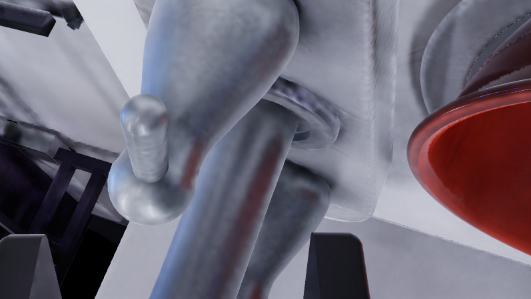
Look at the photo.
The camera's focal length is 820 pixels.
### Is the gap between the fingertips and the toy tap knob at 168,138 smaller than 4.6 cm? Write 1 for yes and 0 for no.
1

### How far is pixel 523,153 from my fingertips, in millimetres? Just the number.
142

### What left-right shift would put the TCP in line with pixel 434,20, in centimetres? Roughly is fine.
5 right

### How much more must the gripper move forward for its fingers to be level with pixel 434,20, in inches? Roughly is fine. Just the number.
3

